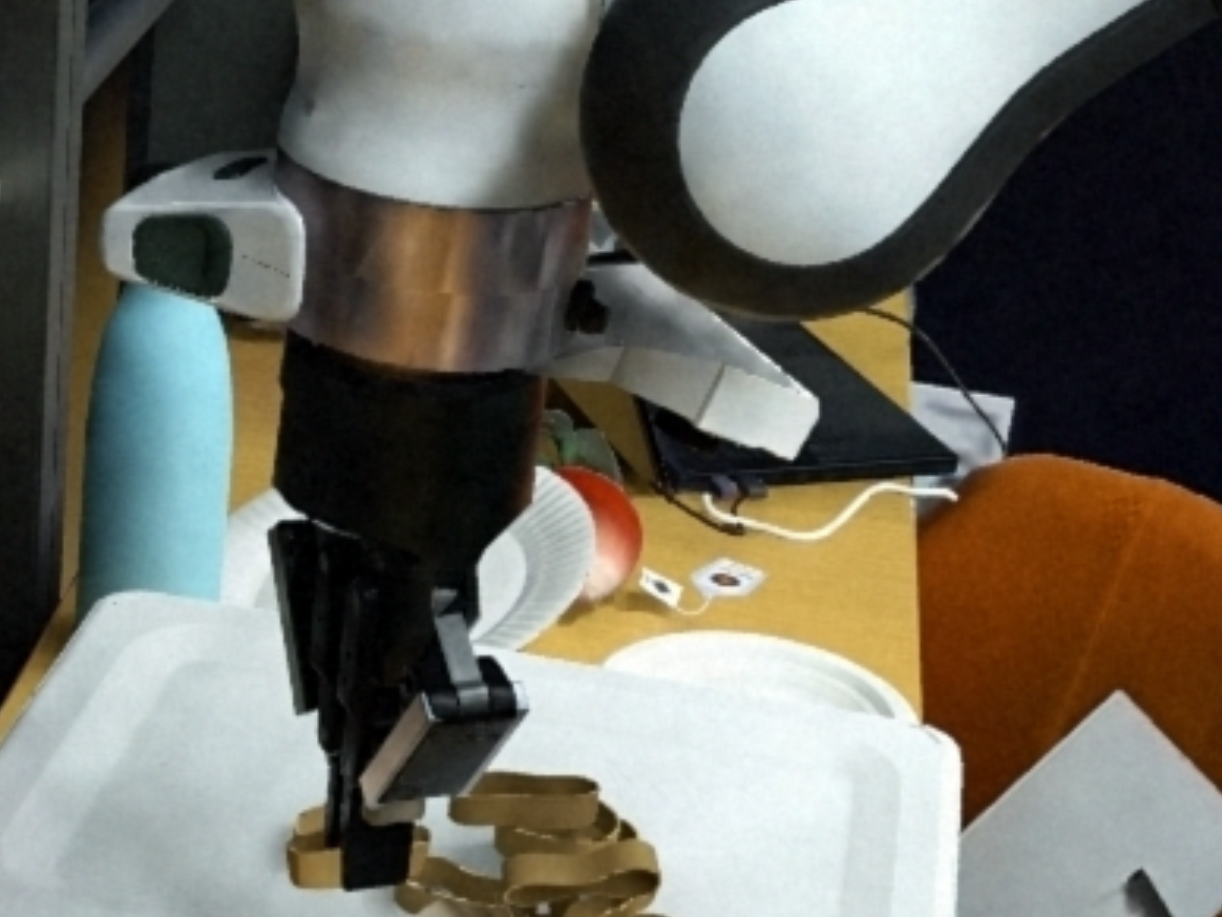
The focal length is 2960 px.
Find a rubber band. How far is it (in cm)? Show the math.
Location: (536, 871)
Edge pixels: (504, 879), (657, 866)
Size in the image = sqrt((657 - 504)**2 + (879 - 866)**2) = 154 px
Physical size ~ 5.3 cm
Distance from the camera = focal length * physical size / size in the image = 2960 * 5.3 / 154 = 101.9 cm
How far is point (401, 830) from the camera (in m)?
0.907
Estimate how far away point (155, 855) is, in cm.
105.4
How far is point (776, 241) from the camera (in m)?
0.702
